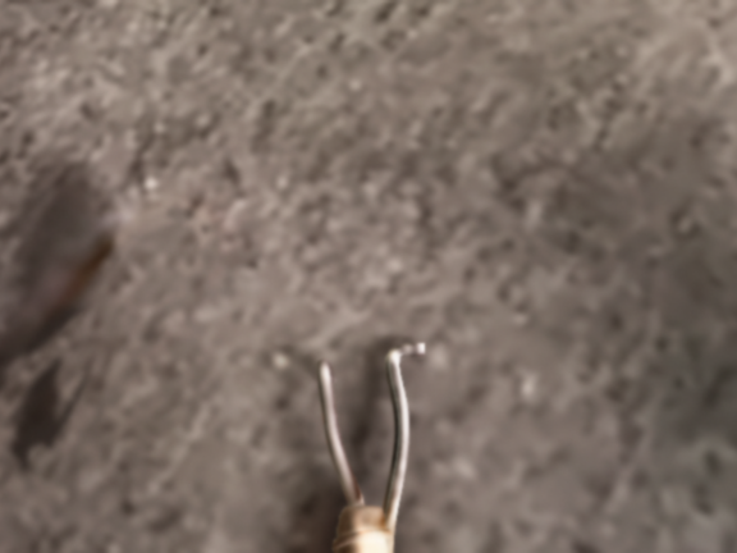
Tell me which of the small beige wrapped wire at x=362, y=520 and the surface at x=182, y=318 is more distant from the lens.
surface at x=182, y=318

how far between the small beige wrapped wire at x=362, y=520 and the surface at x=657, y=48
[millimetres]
134

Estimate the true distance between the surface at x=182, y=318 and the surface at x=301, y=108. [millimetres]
59

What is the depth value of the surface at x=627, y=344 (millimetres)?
172

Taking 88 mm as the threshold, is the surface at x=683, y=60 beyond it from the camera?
yes

